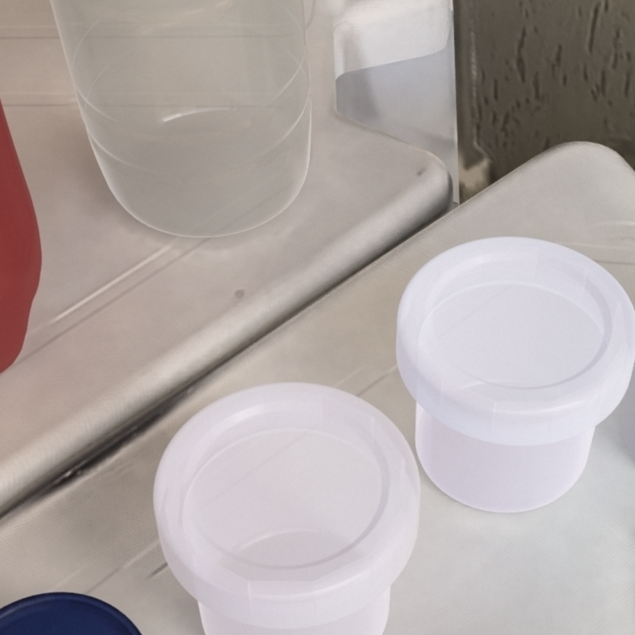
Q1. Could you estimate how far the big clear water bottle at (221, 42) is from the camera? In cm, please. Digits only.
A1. 51.5

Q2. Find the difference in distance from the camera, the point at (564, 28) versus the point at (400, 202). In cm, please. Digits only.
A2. 22.4

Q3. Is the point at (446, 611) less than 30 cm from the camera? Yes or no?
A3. No

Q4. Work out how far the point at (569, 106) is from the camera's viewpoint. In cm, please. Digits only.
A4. 87.4

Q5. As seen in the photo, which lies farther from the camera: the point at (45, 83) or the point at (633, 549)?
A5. point at (45, 83)

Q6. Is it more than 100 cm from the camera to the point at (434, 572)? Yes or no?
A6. No

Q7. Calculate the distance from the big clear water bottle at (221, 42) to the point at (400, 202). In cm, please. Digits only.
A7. 13.3

